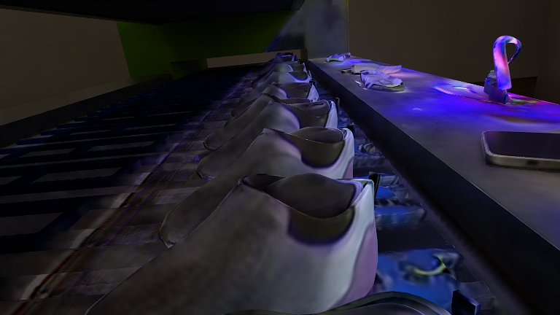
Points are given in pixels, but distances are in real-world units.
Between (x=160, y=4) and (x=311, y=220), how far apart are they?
1089 millimetres

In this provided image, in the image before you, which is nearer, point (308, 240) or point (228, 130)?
point (308, 240)

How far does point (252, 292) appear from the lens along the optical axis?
0.493 feet

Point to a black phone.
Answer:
(534, 151)

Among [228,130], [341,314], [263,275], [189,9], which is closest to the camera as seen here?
[341,314]

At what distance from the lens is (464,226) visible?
270 mm

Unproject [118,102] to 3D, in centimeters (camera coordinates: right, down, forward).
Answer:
(-62.8, -21.4, 121.6)

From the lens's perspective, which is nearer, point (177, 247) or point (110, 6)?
point (177, 247)

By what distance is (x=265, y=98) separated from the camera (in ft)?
1.508

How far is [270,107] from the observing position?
1.228 feet

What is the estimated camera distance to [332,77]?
0.948 metres

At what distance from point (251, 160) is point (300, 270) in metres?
0.112

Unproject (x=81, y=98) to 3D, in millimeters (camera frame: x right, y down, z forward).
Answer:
(-679, -203, 1069)

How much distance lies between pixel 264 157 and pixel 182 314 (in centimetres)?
13.0

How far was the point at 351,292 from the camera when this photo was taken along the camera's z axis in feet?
0.600

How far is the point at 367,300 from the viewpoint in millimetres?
126

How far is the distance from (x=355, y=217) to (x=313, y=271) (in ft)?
0.134

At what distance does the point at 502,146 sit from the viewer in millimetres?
292
